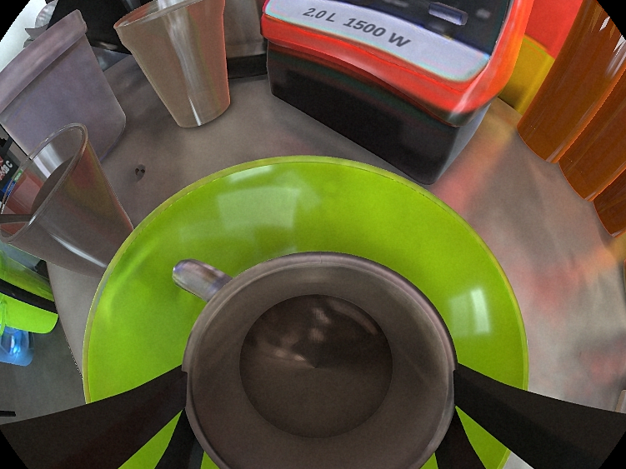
Prompt: Depth of the syrup bottle at (x=560, y=117) from the viewer?
Response: Along the camera's viewing axis, the syrup bottle at (x=560, y=117) is 14cm out.

Prompt: From where this photo was taken, how far away is the translucent plastic cup at (x=165, y=37)?
Response: From the lens, the translucent plastic cup at (x=165, y=37) is about 11cm away.

Prompt: Roughly how far is the translucent plastic cup at (x=165, y=37) from pixel (x=549, y=210) in the actual scene?
Response: The vector from the translucent plastic cup at (x=165, y=37) to pixel (x=549, y=210) has a length of 34cm.

Prompt: How far off is the metallic container at (x=379, y=383) from whoever took this picture?
Response: The camera is separated from the metallic container at (x=379, y=383) by 10cm.

